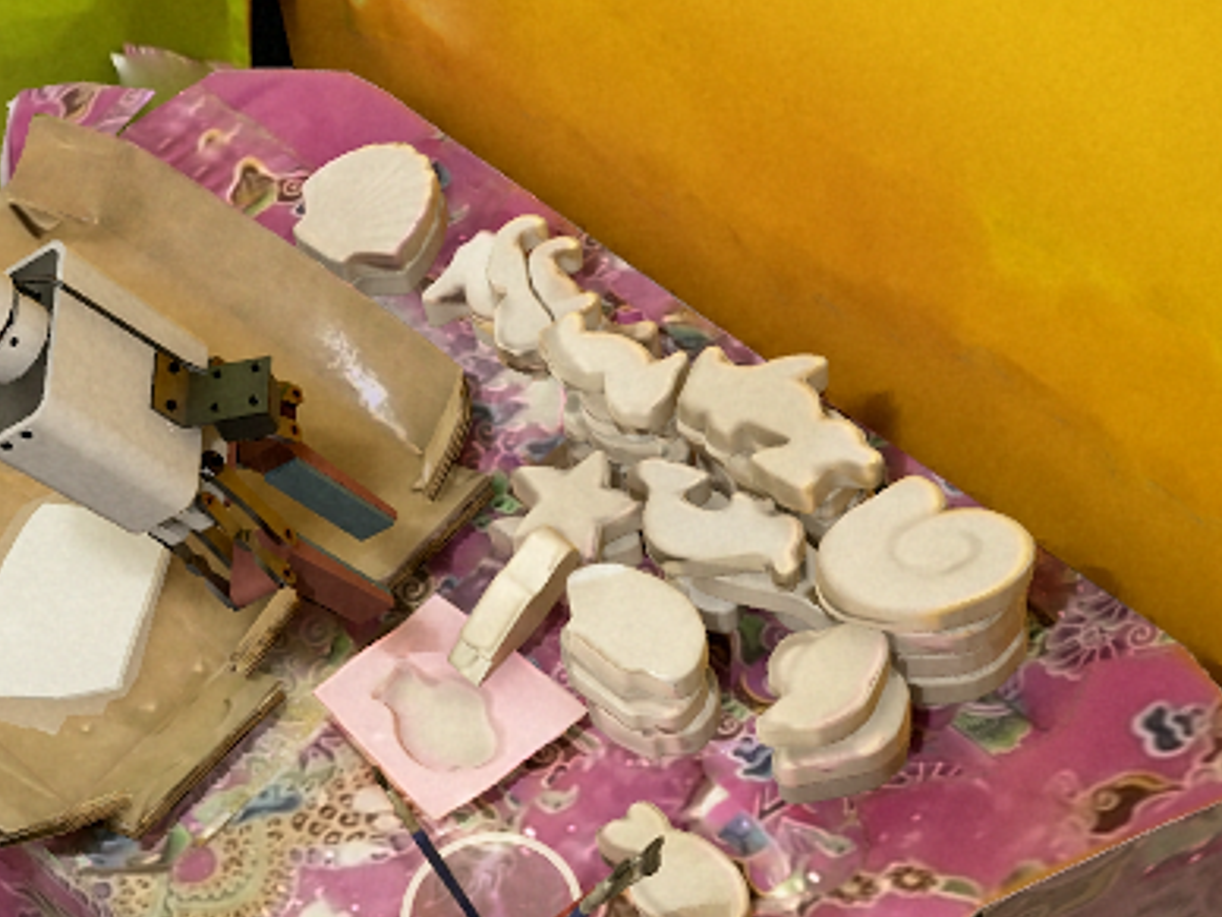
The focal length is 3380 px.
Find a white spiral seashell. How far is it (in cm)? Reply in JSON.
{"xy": [933, 575], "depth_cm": 141.2}
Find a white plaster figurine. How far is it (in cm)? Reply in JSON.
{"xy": [845, 675], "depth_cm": 141.4}
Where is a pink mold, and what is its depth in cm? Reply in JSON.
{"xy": [407, 726], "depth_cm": 148.9}
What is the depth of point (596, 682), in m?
1.458
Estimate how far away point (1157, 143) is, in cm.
135.7
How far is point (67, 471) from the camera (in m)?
1.289
